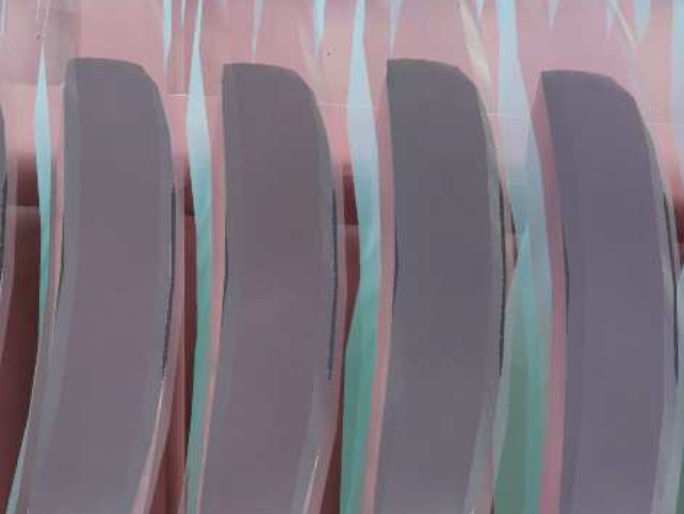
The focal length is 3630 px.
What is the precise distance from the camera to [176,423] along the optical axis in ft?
1.73

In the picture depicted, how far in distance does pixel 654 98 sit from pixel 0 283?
0.15 meters

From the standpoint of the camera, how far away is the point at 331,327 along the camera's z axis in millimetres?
474

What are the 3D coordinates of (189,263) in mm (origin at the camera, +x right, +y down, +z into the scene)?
(-23, 1, 553)

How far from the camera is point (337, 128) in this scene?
562 millimetres

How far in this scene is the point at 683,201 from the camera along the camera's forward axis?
56.3 centimetres

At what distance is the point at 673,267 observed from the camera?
0.49m

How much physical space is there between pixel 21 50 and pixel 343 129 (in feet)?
0.18

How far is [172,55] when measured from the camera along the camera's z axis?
1.863 feet

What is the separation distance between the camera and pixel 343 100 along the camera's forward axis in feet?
1.90

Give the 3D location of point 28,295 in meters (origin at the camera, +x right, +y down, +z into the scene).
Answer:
(-0.047, 0.006, 0.547)

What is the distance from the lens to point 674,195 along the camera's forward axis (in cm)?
56.3

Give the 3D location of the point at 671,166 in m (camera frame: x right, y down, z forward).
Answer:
(0.052, -0.014, 0.566)

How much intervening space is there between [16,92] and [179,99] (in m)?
0.03

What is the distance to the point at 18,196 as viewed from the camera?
55.4 cm
